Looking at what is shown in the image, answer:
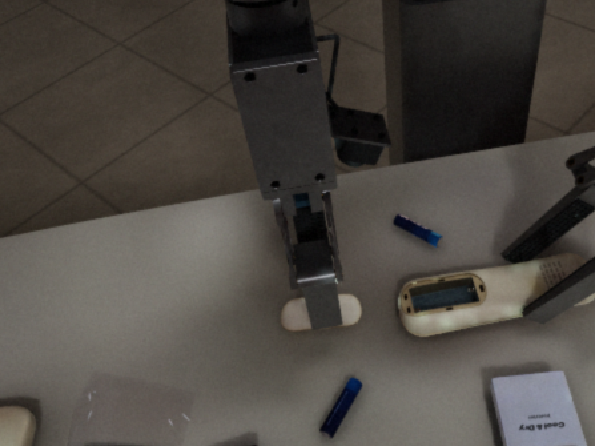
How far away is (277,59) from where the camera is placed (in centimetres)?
29.9

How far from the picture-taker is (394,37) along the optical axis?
0.683m

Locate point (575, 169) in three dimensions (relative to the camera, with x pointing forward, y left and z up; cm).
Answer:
(46.8, -19.7, 3.8)

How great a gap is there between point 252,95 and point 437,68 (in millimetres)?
397

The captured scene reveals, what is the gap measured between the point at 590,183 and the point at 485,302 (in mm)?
110

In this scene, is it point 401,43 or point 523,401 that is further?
point 401,43

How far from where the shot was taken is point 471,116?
70.7 cm

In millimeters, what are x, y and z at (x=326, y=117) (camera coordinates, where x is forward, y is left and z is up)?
(319, -14, 49)

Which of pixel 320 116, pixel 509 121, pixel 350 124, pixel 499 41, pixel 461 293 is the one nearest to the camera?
pixel 320 116

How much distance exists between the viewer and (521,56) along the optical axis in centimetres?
65.5

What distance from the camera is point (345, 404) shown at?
0.453m

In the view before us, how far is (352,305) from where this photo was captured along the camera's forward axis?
1.685 feet

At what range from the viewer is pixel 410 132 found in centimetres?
72.1

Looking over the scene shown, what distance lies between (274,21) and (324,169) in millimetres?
77

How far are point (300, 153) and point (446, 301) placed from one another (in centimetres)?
21.7

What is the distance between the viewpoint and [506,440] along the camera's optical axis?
411 mm

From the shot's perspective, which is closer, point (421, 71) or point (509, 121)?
point (421, 71)
